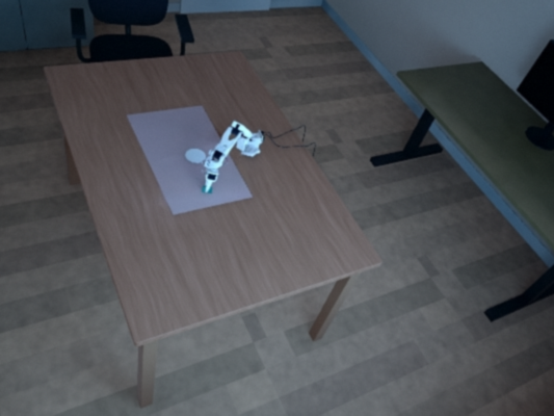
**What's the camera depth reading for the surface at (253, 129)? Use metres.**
2.50 metres

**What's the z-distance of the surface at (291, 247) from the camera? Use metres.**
2.09 metres

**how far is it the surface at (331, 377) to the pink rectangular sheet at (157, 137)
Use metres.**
1.43 metres

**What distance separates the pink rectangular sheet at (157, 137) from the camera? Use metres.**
2.32 metres

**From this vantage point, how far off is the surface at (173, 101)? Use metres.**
2.51 metres

